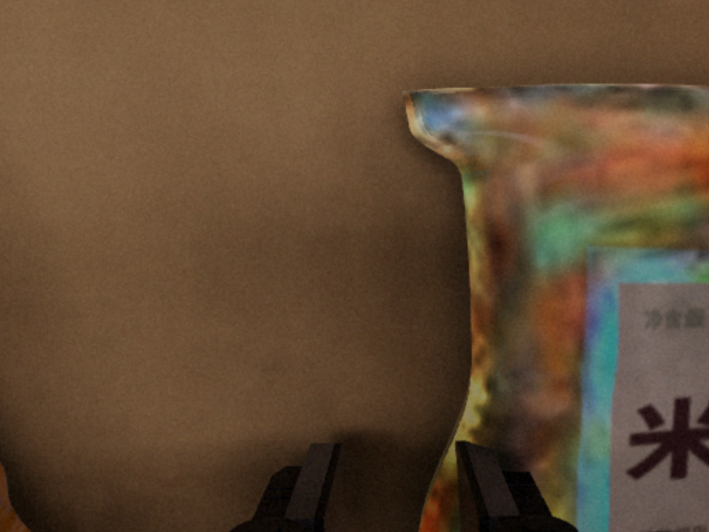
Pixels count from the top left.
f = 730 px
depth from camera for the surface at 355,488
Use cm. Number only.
16.6
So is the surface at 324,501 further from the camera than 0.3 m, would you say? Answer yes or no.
No
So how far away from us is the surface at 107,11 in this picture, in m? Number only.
0.148
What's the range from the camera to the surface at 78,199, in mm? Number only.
152
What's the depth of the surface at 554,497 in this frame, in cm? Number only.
14.3
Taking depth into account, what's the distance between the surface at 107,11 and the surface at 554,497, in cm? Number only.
13.2
